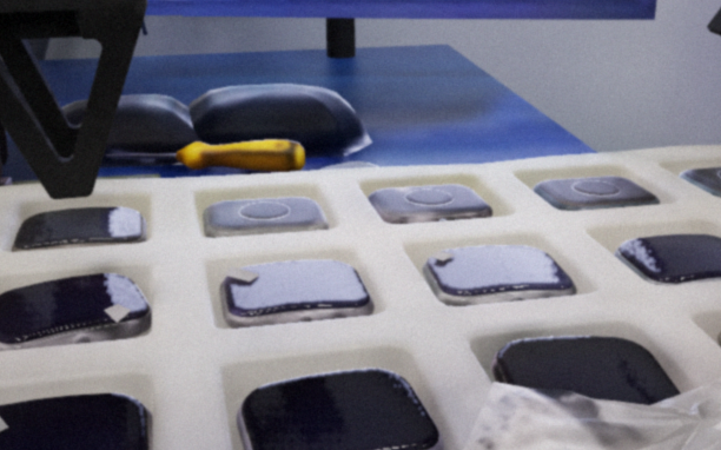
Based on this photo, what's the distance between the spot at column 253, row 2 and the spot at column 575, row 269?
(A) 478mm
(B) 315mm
A
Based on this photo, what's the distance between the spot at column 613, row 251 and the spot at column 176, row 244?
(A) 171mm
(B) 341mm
A
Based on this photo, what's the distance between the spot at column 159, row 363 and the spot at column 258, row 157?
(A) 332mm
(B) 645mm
A
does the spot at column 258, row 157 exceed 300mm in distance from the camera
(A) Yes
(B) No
A
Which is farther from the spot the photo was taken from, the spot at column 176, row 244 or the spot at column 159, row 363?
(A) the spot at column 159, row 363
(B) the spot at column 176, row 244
B
